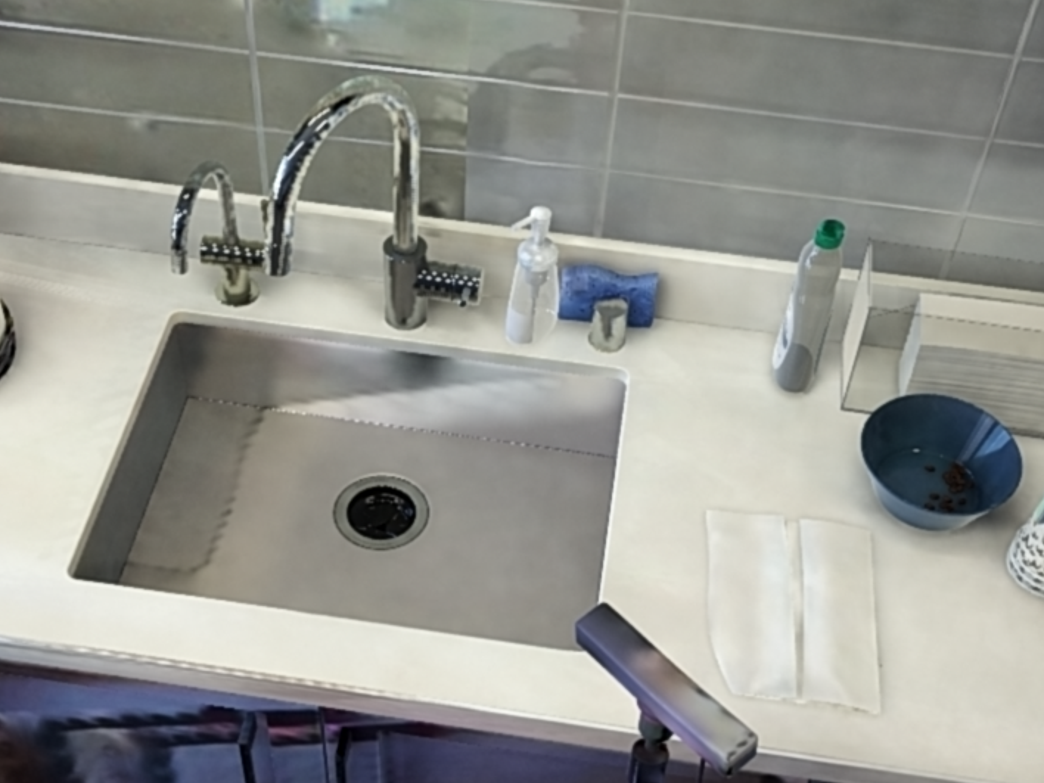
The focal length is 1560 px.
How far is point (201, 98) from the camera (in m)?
1.79
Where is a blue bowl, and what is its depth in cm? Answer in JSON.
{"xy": [900, 449], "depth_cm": 178.6}
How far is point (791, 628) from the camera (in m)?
1.62
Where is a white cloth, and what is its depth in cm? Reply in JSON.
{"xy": [808, 643], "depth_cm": 161.4}
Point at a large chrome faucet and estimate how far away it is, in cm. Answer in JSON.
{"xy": [285, 173], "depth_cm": 155.5}
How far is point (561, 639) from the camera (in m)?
1.81
